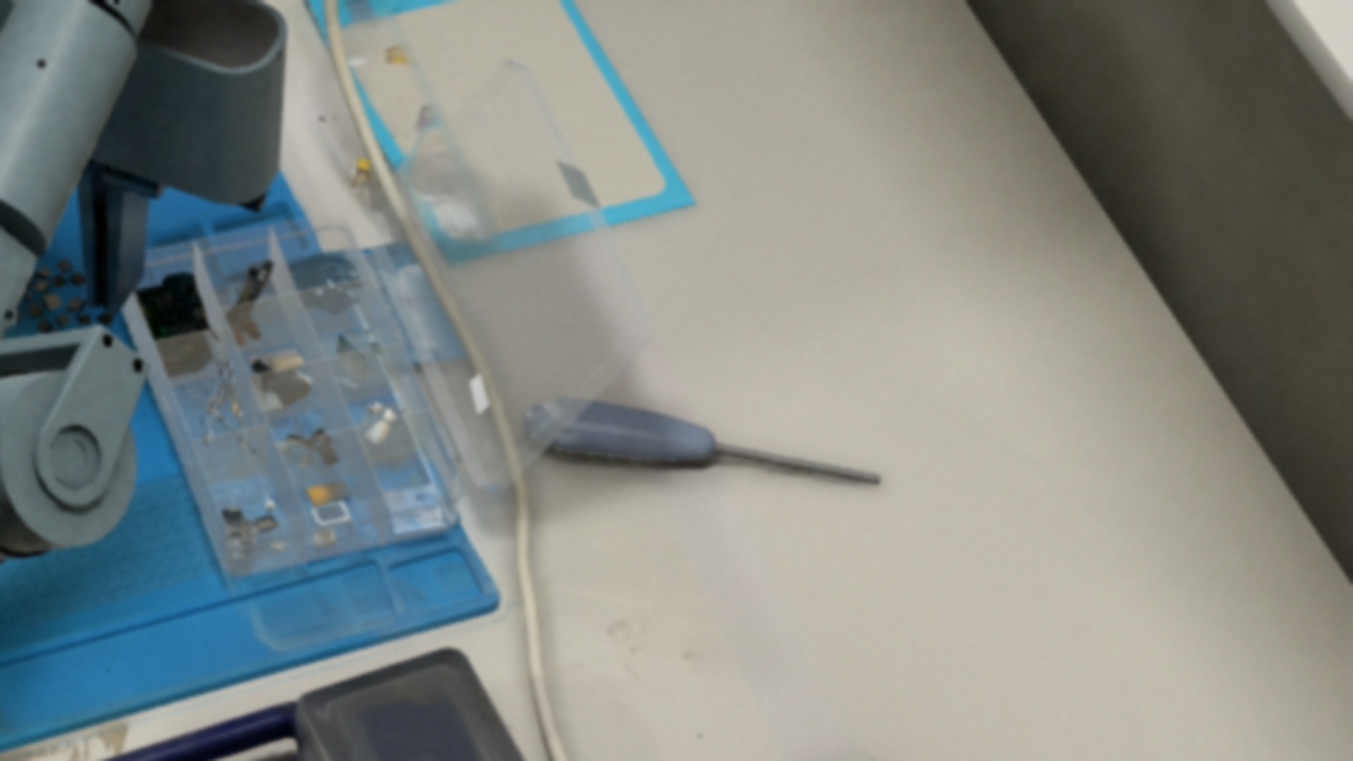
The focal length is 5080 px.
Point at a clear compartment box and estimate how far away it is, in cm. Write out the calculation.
Position in the image: (211, 469)
Edge pixels: (174, 438), (404, 348)
Span in pixels = √((404 - 174)² + (438 - 348)²) = 247 px
Real span ≈ 11.9 cm
Distance = focal length × real span / span in pixels = 5080 × 11.9 / 247 = 244.7 cm
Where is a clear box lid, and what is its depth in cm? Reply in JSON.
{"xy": [517, 279], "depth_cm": 236.2}
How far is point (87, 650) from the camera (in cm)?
230.3
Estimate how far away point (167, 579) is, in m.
2.334
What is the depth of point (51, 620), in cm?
231.4
